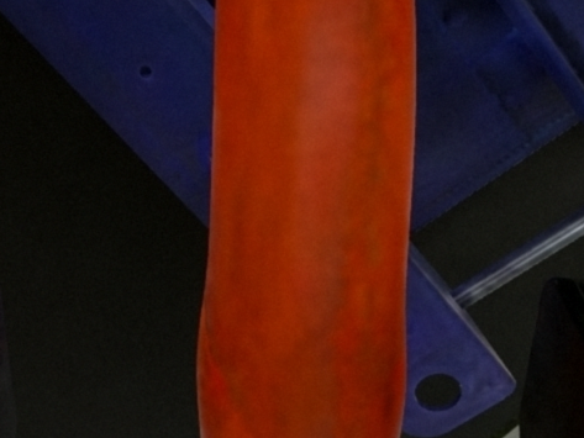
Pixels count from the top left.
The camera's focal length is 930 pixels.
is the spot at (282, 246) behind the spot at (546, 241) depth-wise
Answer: no
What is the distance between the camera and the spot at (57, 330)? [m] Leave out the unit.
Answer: 0.280
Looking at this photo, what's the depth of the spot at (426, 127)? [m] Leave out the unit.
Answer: 0.254
